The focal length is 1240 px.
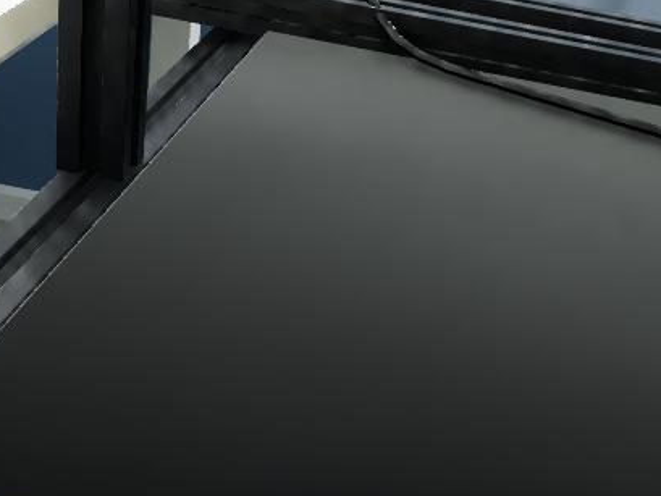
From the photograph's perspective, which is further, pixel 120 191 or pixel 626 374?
pixel 120 191

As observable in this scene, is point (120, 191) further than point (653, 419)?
Yes

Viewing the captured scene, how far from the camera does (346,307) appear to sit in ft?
1.513

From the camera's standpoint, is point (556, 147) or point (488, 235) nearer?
point (488, 235)

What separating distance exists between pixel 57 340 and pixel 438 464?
13.4 centimetres

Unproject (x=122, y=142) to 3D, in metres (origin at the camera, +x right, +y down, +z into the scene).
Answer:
(-0.089, -0.044, 0.542)

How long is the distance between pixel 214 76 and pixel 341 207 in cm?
18.2

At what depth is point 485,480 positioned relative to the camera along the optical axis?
1.223ft

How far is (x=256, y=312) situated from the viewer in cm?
45.0

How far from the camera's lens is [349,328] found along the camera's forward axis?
44.7cm

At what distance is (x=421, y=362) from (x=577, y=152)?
0.821 feet

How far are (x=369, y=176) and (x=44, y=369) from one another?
0.723 feet

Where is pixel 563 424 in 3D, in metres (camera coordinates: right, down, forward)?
(0.077, 0.059, 0.407)

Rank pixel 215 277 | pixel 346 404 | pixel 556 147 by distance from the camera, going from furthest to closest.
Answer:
pixel 556 147
pixel 215 277
pixel 346 404

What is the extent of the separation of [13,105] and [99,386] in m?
1.791

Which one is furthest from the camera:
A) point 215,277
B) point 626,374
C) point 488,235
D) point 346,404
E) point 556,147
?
point 556,147

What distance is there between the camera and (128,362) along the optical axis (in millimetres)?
409

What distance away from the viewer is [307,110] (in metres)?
0.647

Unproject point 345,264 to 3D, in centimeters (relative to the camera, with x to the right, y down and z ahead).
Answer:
(0.6, 0.6, 49.4)

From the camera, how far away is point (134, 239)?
0.490 metres

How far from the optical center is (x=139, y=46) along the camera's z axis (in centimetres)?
54.3

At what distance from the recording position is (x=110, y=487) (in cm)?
35.0

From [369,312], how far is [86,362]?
0.108 m
